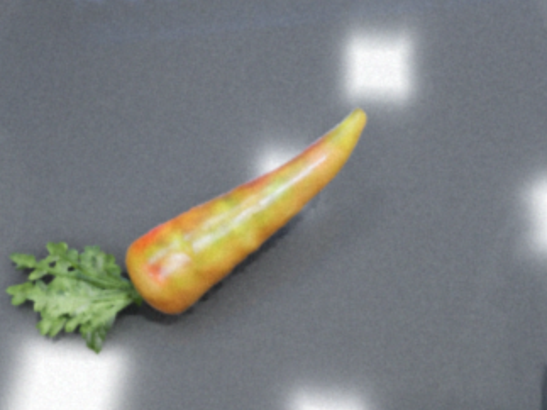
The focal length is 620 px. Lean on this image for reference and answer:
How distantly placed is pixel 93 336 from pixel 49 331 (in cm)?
2.2

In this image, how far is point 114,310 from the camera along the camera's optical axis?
0.966 ft

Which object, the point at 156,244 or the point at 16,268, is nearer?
the point at 156,244

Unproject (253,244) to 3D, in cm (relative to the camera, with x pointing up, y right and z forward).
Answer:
(-1.9, -1.0, 29.4)

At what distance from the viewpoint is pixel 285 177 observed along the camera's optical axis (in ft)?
0.968

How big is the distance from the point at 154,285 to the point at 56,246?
0.229 feet

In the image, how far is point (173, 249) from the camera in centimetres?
28.4

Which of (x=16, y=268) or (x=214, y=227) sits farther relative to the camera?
(x=16, y=268)

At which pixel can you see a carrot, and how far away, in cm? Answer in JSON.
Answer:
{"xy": [178, 283], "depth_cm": 28.3}

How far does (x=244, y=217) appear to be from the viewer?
28.9 centimetres

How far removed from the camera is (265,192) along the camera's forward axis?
0.292 meters

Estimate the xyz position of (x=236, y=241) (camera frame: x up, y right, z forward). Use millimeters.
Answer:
(-17, -17, 289)

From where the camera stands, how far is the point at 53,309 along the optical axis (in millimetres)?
288

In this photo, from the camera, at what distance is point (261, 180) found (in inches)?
11.68

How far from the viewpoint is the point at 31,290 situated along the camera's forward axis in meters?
0.305

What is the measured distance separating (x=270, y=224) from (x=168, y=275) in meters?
0.053

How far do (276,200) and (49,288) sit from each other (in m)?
0.119
